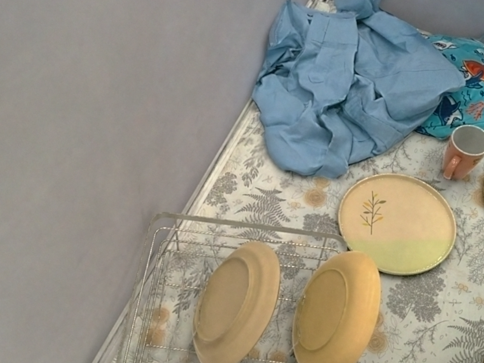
Measured across, the pink mug comes to 6.5 centimetres.
The actual length of the pink mug is close to 10.3 centimetres.
